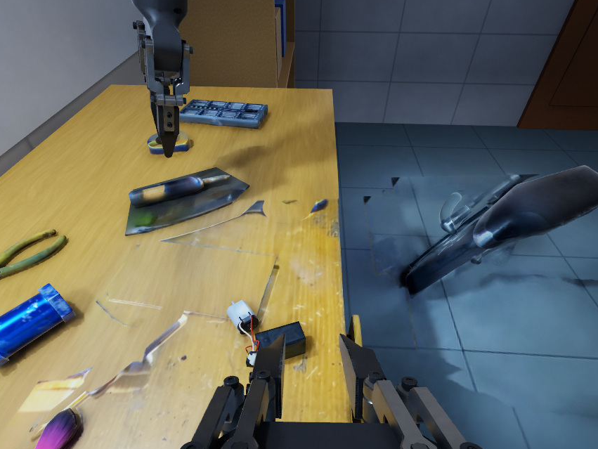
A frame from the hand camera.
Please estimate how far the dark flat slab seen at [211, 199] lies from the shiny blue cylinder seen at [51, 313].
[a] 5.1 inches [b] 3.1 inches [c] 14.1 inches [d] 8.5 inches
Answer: [d]
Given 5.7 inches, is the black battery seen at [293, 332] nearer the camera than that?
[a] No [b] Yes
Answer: [a]
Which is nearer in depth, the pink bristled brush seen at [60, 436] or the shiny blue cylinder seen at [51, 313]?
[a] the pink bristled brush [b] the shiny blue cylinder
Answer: [a]
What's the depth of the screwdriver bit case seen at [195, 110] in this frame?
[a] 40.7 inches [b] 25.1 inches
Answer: [b]
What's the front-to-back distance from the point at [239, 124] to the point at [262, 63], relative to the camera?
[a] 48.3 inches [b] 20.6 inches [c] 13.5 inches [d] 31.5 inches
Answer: [b]
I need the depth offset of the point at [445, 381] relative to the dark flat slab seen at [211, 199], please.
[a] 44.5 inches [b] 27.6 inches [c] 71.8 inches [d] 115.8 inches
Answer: [b]
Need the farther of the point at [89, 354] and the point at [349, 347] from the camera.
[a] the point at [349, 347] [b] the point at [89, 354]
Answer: [b]
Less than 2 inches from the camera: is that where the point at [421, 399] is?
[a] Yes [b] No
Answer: [b]
